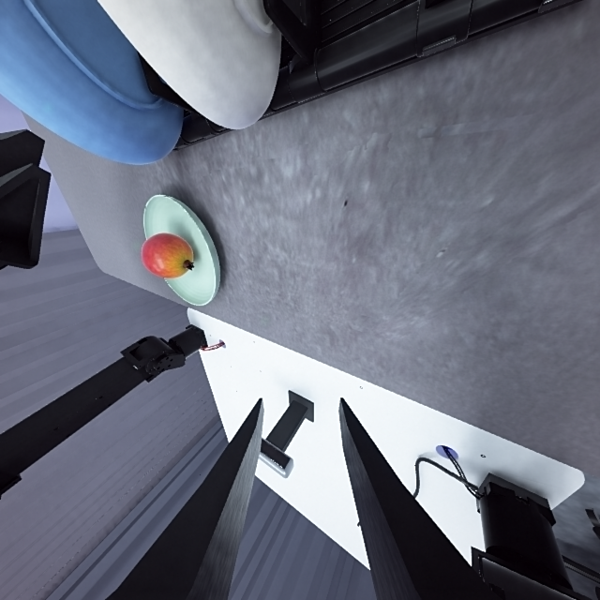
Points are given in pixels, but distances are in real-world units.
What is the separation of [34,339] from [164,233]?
4.066ft

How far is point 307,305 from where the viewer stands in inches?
12.17

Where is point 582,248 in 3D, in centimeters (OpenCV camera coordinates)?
(20.4, -3.7, 15.1)

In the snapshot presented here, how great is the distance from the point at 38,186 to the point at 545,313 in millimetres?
420

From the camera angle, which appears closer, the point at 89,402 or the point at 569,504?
the point at 89,402

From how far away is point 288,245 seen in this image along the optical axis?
0.930 ft

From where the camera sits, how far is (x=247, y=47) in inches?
4.49

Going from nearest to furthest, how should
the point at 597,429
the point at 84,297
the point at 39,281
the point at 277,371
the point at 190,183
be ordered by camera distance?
the point at 597,429 < the point at 190,183 < the point at 277,371 < the point at 39,281 < the point at 84,297

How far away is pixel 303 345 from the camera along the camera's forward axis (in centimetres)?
35.1

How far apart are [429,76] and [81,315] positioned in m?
1.609

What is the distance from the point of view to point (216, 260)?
339mm

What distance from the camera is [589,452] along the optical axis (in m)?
0.200

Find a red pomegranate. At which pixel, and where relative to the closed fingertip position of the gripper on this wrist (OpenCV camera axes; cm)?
[158, 250], offset (-22.7, -13.1, 23.2)

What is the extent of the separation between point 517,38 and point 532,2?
0.023m

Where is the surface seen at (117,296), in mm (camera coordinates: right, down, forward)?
(-1086, -20, 1242)

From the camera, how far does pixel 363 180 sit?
0.674 feet

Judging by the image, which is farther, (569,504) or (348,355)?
(569,504)

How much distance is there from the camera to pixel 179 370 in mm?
1696
